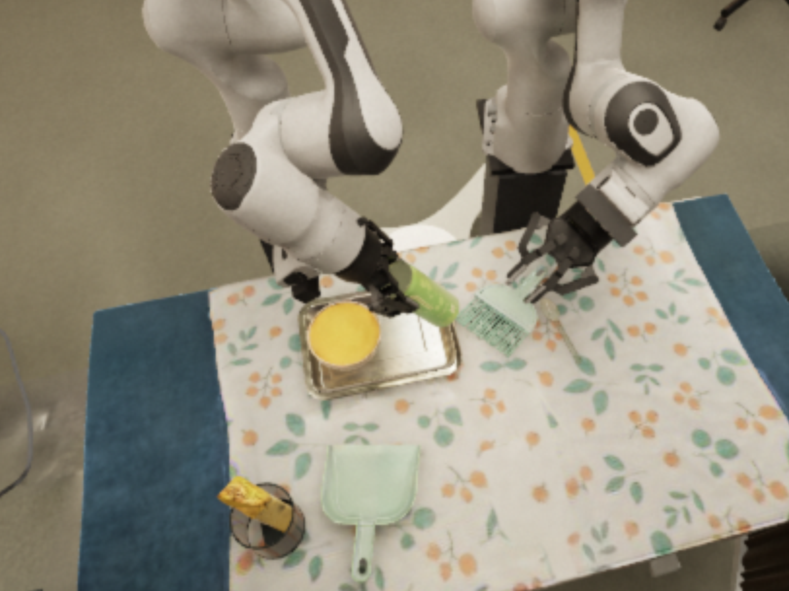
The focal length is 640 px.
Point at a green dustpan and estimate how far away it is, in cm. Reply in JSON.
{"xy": [370, 502], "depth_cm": 92.5}
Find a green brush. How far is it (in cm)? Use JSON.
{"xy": [506, 308], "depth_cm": 110.0}
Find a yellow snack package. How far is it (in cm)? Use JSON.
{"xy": [259, 500], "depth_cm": 76.6}
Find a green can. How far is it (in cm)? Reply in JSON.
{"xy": [432, 306], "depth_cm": 93.6}
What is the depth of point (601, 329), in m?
1.090
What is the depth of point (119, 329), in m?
1.068
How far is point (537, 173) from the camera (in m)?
1.276
